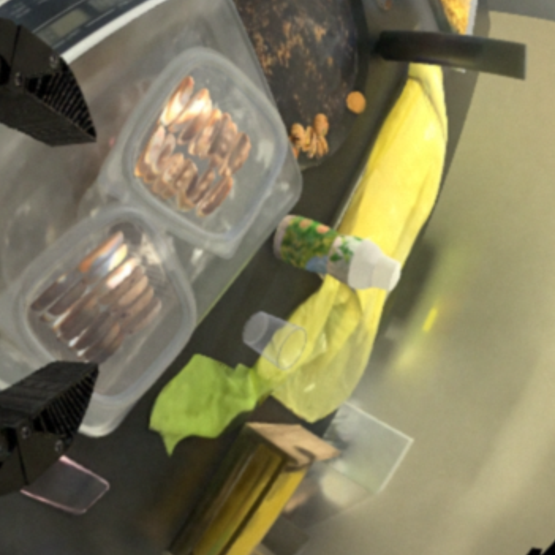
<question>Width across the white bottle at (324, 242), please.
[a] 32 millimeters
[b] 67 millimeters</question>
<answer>b</answer>
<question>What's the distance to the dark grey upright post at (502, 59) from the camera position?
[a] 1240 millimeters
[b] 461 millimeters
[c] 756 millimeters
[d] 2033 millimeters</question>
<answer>b</answer>
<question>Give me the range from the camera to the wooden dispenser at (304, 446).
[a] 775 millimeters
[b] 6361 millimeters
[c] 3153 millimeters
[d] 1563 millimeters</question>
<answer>a</answer>
